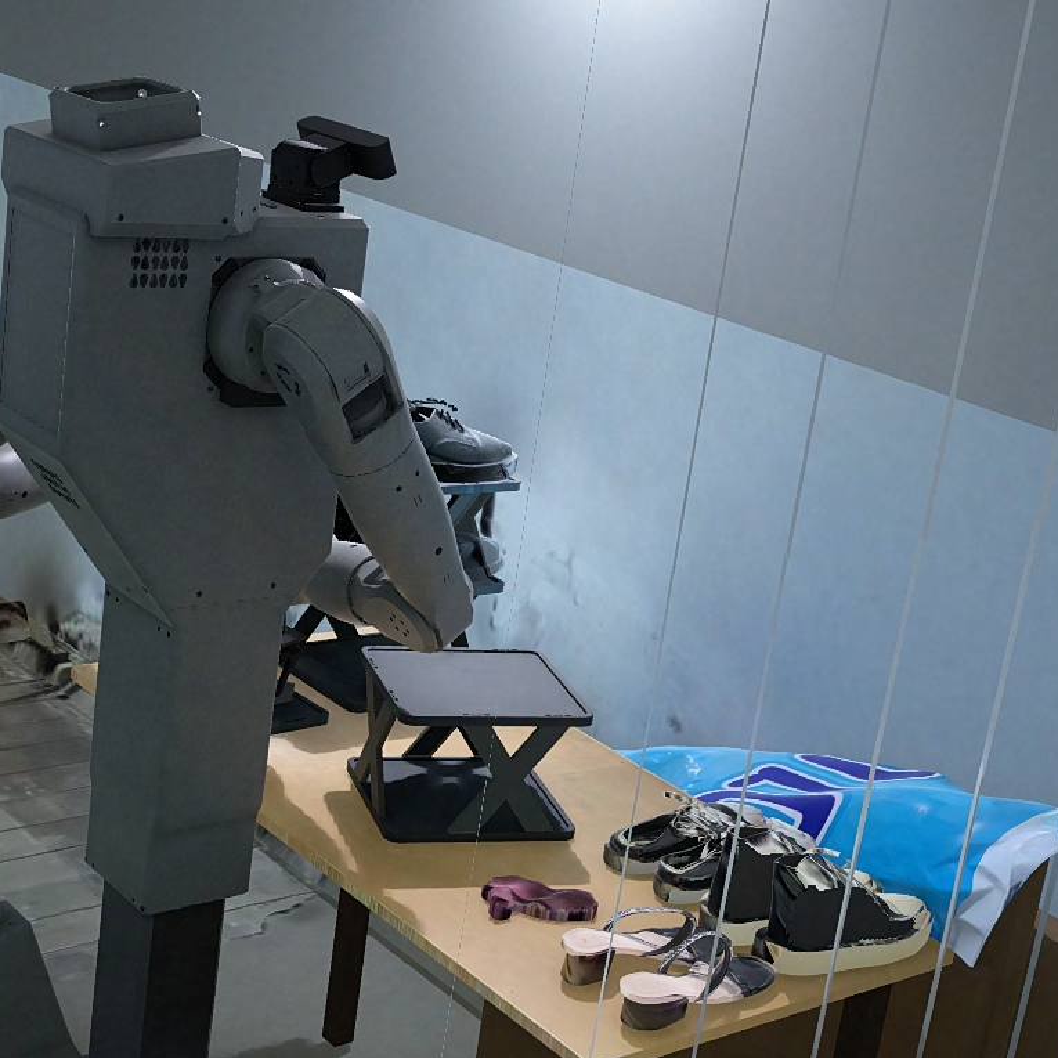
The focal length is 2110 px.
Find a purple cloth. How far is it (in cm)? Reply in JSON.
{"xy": [502, 907], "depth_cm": 258.4}
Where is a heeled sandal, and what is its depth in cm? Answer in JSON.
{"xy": [647, 938], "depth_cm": 256.5}
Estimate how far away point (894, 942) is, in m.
2.62
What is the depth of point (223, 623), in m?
2.57
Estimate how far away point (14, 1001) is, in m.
2.61
